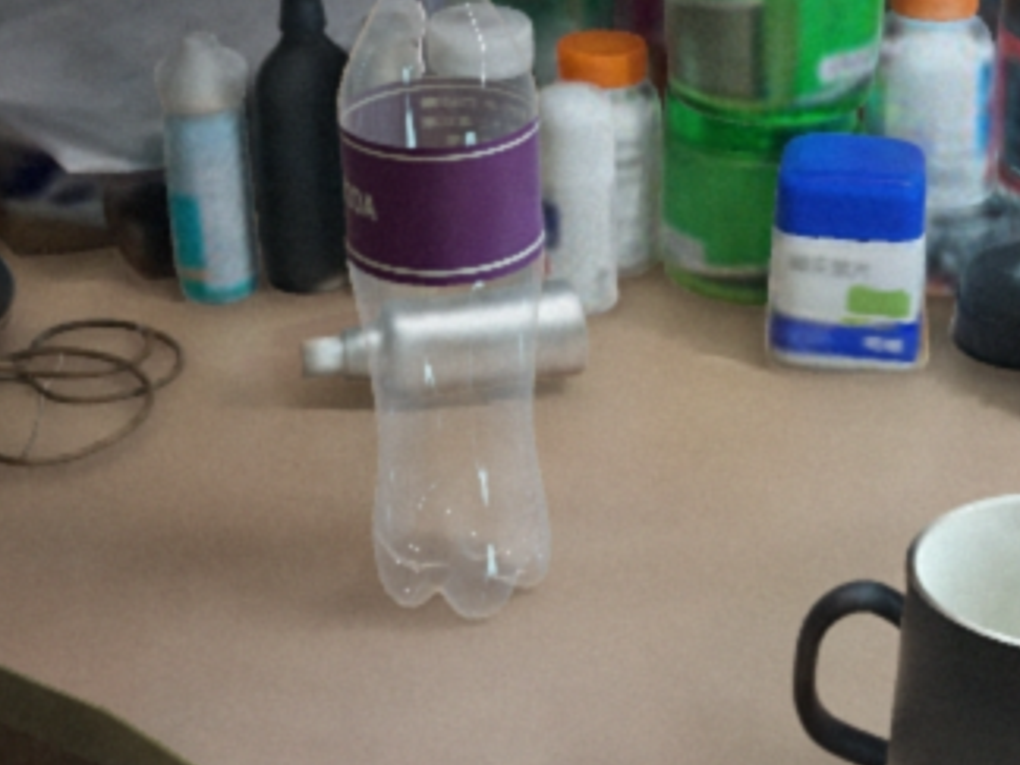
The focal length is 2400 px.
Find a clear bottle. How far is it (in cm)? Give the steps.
Position in the image: (423, 231)
Edge pixels: (352, 288), (541, 279)
Size in pixels = √((541 - 352)² + (288 - 279)²) = 189 px
Actual size ≈ 6.3 cm
Depth = focal length × actual size / size in pixels = 2400 × 6.3 / 189 = 80.0 cm
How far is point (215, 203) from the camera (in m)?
1.068
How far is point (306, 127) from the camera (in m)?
1.059
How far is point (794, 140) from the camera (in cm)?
101.5
